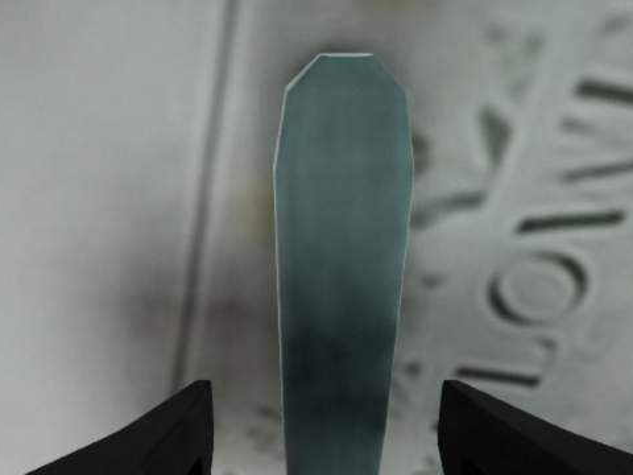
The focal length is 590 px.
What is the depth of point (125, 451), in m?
0.069
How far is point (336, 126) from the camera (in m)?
0.086
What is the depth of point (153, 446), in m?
0.071
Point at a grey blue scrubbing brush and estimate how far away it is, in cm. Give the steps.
Position in the image: (354, 228)
Edge pixels: (277, 263), (404, 263)
Size in the image = 404 - 277 = 127 px
Actual size ≈ 2.1 cm
Distance = focal length * actual size / size in the image = 590 * 2.1 / 127 = 9.8 cm
